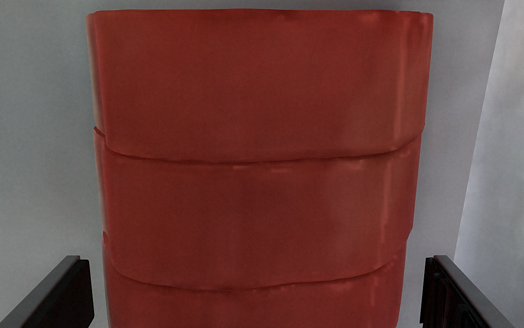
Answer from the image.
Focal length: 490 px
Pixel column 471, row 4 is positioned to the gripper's right.
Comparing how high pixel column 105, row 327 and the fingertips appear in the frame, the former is lower.
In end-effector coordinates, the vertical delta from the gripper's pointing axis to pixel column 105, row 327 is 1.6 inches down.
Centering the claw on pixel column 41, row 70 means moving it 2.9 inches to the left and 2.3 inches up.
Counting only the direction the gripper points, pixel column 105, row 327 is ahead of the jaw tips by 1.7 inches.
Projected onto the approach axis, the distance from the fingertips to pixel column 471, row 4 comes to 1.5 inches.
